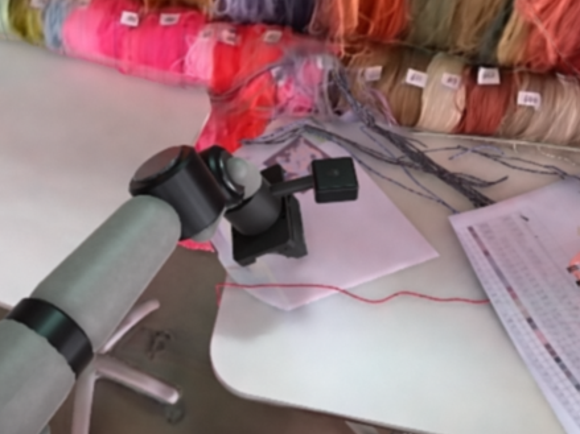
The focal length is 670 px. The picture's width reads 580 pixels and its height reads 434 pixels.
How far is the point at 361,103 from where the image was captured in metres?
0.87

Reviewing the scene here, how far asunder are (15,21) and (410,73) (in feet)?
1.85

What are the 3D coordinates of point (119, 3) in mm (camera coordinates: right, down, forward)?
(-237, -297, 886)

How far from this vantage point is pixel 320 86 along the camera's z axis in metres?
0.85

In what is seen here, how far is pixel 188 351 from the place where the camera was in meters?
1.67

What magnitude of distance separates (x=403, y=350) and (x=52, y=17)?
643 mm

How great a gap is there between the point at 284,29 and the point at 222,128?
175mm

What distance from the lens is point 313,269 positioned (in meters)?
0.76

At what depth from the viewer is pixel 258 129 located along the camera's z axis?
3.049 feet

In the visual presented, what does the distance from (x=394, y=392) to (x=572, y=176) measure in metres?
0.36

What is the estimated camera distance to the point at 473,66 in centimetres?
83.4

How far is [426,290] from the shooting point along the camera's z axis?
0.76 metres

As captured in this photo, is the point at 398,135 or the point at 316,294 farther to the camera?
the point at 398,135

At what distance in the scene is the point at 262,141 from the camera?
0.86 metres

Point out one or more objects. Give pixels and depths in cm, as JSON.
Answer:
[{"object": "thread rack", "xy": [535, 143], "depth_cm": 83.8}]

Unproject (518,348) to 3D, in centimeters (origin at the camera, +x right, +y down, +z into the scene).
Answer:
(23.2, 13.4, 72.2)
